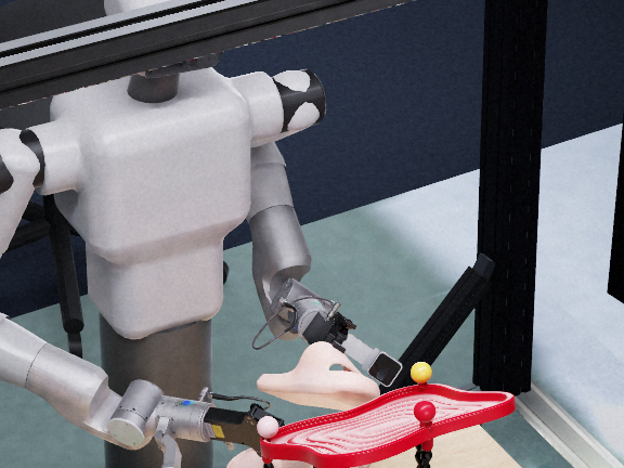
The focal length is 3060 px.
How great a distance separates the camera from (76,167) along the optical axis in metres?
4.348

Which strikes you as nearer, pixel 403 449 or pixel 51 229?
pixel 403 449

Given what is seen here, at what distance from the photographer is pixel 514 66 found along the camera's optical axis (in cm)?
551.5

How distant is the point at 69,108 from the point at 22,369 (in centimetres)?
38.8

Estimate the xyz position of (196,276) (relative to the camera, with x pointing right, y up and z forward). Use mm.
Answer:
(-170, -63, 4521)

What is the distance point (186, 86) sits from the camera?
441.9 centimetres

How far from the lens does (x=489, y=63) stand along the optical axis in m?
5.570

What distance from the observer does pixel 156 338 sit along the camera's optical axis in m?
4.544

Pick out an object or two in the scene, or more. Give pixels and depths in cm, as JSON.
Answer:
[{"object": "pink slipper", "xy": [312, 384], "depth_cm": 437.4}]

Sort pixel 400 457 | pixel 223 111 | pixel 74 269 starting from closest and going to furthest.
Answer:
1. pixel 223 111
2. pixel 400 457
3. pixel 74 269

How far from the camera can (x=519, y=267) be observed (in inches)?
226.68

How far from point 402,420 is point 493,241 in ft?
5.189

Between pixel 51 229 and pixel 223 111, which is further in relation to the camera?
pixel 51 229

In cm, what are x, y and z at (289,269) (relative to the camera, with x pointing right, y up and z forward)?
(-3.4, -5.4, 471.4)

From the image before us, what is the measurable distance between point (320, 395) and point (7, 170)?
1.802ft

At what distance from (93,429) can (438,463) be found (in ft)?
1.892

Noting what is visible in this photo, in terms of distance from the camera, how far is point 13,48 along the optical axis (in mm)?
2646

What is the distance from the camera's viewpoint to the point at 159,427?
4.392m
